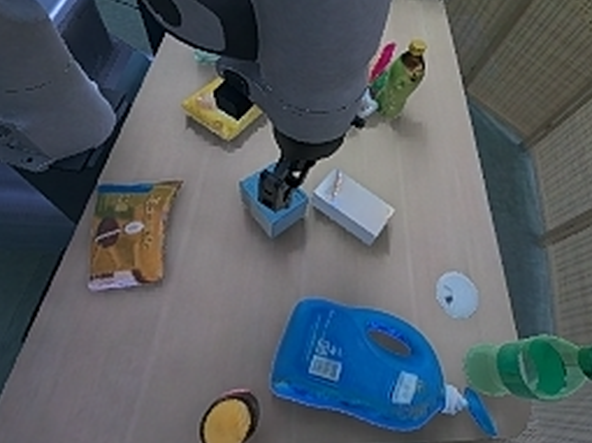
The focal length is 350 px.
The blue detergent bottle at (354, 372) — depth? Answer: approximately 46.2 centimeters
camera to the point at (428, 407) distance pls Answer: approximately 45.4 centimeters
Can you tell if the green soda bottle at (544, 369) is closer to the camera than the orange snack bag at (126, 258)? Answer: yep
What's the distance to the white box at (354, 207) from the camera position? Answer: approximately 57.9 centimeters
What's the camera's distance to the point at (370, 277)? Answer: approximately 58.5 centimeters
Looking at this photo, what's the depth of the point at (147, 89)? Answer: approximately 69.0 centimeters
